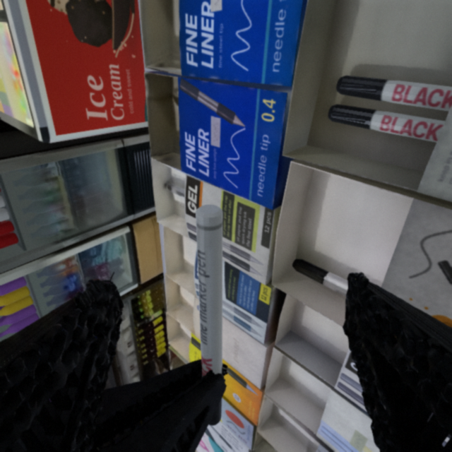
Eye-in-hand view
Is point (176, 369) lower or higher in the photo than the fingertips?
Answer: Lower
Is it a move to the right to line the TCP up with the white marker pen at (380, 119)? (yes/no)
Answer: Yes
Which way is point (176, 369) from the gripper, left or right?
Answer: Left
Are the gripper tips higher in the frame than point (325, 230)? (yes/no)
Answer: No
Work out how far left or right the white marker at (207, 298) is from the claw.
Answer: 0.9 centimeters left
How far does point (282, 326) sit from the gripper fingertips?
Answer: 18.4 centimeters
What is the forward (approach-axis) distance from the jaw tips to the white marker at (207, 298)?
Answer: 2.0 centimeters
